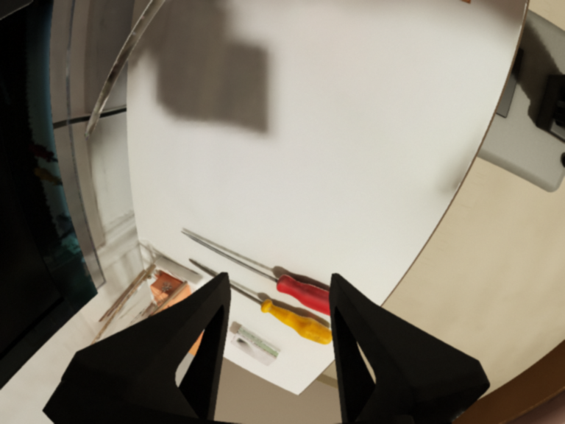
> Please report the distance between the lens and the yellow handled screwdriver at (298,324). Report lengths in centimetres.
28.7
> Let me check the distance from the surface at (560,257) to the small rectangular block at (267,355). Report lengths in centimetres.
125.5
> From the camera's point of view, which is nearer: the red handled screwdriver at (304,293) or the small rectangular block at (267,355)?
red handled screwdriver
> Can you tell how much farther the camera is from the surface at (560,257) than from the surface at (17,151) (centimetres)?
53.6
